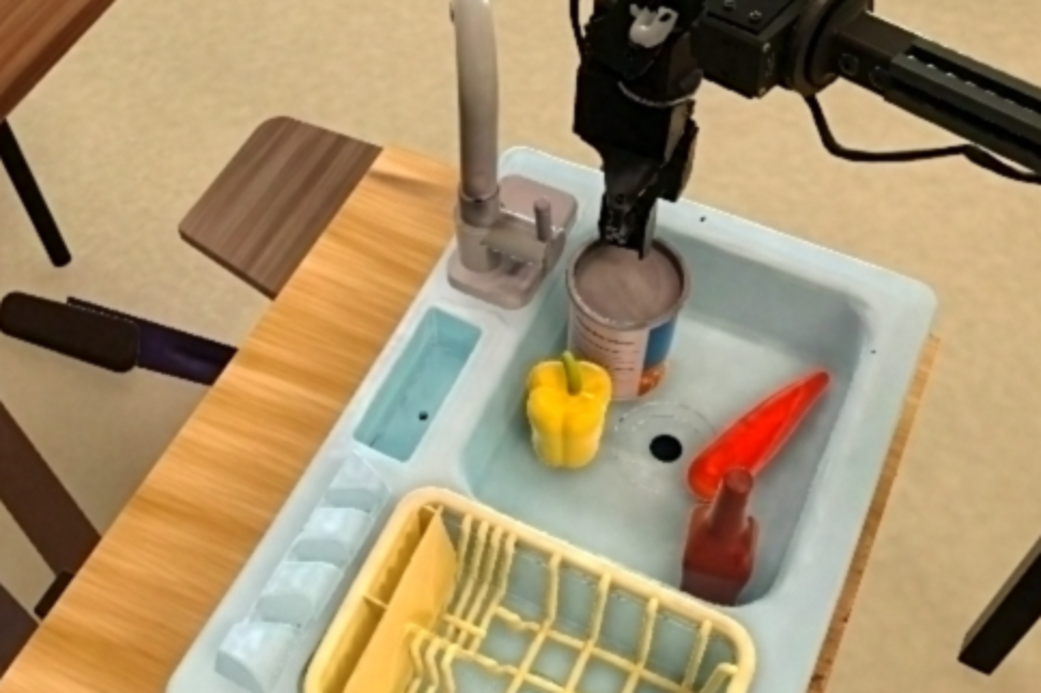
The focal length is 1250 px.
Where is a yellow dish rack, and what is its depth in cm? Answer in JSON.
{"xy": [377, 655], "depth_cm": 58.4}
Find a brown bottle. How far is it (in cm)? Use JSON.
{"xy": [715, 564], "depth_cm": 61.4}
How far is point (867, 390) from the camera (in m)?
0.656
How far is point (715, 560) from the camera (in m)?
0.613
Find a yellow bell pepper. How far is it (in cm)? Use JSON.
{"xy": [577, 392], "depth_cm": 66.4}
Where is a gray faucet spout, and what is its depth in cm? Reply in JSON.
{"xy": [476, 119], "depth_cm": 61.3}
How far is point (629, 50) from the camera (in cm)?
56.2
